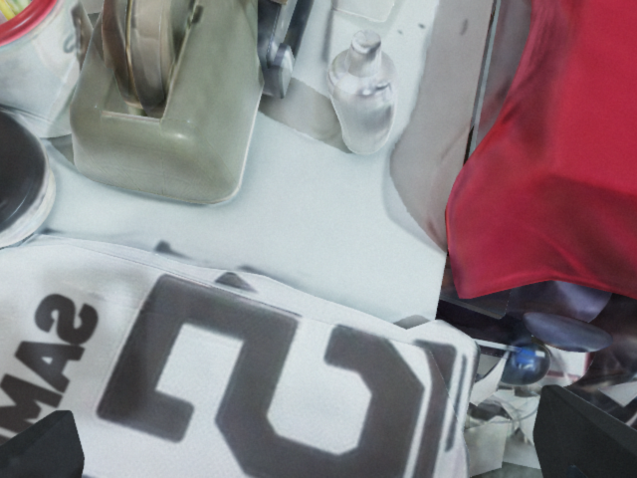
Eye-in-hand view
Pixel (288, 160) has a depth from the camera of 360 millimetres.
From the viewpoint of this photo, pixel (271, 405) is 296 millimetres away.
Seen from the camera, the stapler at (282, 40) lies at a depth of 358 millimetres.
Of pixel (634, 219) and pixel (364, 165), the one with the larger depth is pixel (364, 165).
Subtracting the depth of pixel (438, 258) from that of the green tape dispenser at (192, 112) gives -62 millimetres.
